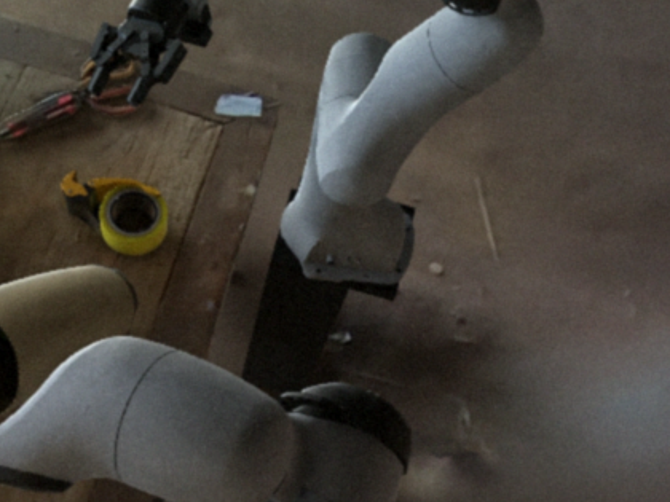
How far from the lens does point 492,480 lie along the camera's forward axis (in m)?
2.20

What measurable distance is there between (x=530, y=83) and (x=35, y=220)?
1584 millimetres

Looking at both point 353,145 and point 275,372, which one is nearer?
point 353,145

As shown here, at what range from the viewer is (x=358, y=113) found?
1.27 meters

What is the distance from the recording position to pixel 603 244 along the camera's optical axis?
2.54 metres

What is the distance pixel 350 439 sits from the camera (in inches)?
30.15

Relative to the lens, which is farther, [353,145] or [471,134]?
[471,134]

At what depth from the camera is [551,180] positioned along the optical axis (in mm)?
2599

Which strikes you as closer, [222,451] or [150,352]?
[222,451]

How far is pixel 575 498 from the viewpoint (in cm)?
221.6

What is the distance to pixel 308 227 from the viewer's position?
1.55m

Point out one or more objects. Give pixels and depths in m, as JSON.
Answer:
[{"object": "scissors", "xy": [115, 110], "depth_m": 1.690}, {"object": "yellow tape dispenser", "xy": [120, 198], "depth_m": 1.579}, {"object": "paper scrap", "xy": [230, 107], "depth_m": 1.743}]

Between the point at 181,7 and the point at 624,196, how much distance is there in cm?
159.7

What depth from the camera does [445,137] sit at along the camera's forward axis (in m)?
2.60

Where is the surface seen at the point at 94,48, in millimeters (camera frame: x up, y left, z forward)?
(282, 334, 1360)

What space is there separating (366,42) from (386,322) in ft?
3.52

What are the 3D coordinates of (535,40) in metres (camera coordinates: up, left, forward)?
(0.240, -0.227, 1.149)

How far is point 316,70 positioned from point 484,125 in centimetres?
46.4
